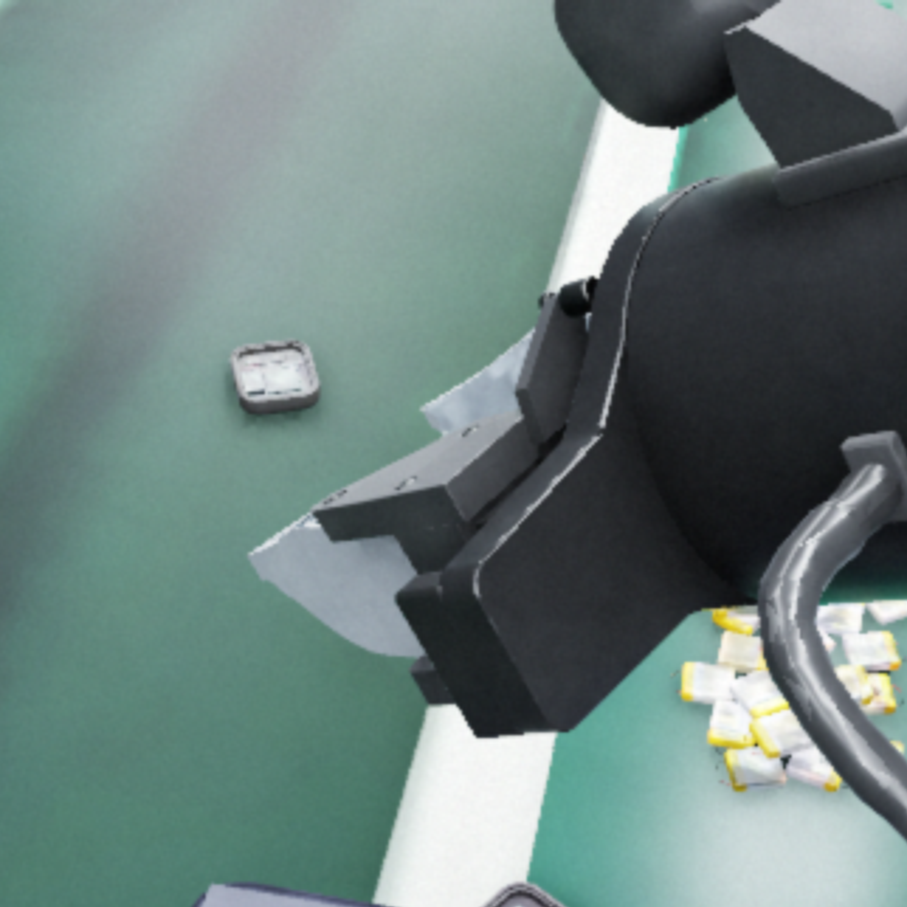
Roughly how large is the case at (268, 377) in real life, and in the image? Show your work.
Physical span ~ 3.7 cm
Opposite edges: (233, 382), (317, 372)
Span in the image = sqrt((317 - 233)**2 + (382 - 372)**2) = 85 px
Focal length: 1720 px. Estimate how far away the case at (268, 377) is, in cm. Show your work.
Depth = focal length * physical span / span in the image = 1720 * 3.7 / 85 = 74.9 cm
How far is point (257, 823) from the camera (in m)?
0.58
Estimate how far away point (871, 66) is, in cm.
21.9
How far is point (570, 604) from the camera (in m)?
0.23
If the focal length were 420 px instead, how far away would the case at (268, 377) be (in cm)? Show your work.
Depth = focal length * physical span / span in the image = 420 * 3.7 / 85 = 18.3 cm
